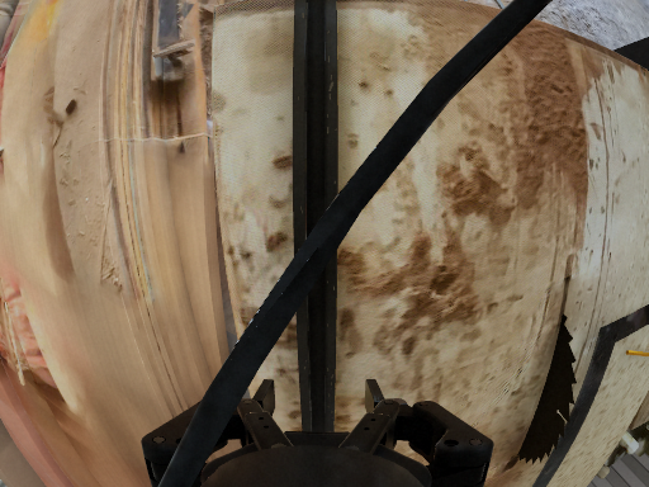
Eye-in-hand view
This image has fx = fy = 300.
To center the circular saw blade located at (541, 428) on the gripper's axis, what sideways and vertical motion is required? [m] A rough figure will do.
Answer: right 0.27m; down 0.12m
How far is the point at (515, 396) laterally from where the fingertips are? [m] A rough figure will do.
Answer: right 0.22m
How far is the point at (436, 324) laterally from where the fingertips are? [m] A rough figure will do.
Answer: right 0.10m
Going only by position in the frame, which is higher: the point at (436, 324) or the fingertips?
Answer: the point at (436, 324)
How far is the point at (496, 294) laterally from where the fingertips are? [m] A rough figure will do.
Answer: right 0.16m
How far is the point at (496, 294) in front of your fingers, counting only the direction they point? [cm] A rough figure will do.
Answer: 4cm
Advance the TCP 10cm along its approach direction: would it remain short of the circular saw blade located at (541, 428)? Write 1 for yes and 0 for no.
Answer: 0
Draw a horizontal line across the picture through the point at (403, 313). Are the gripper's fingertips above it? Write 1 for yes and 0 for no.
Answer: 0
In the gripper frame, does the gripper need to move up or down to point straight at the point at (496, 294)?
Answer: up
